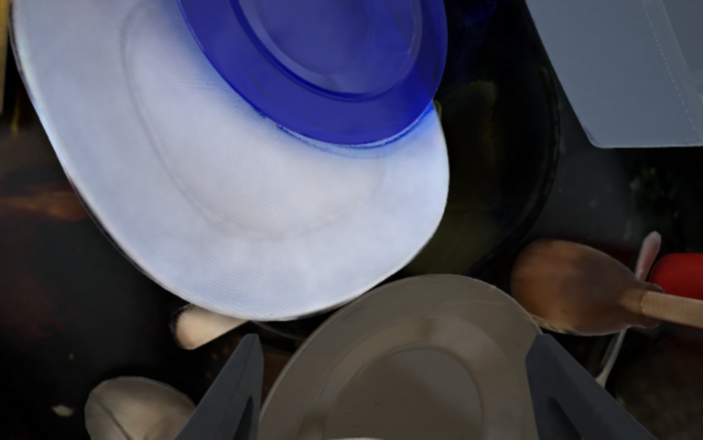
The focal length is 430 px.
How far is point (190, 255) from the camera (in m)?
0.206
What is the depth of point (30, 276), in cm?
19.7
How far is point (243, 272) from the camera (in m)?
0.220
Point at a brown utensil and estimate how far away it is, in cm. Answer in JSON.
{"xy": [572, 273], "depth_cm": 26.4}
